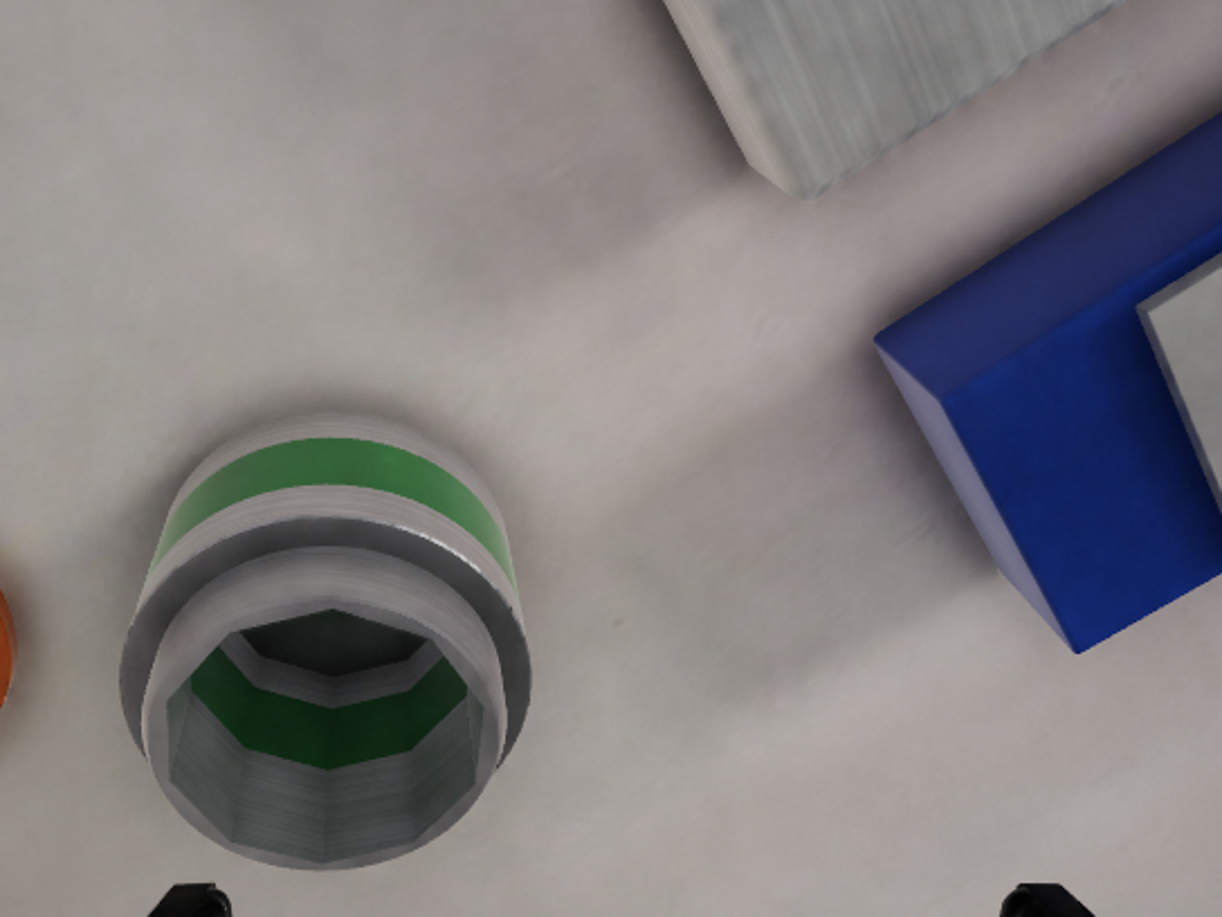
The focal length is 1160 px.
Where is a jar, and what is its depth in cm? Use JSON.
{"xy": [306, 733], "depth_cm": 16.9}
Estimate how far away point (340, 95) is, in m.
0.147
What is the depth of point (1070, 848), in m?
0.228
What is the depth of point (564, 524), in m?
0.181
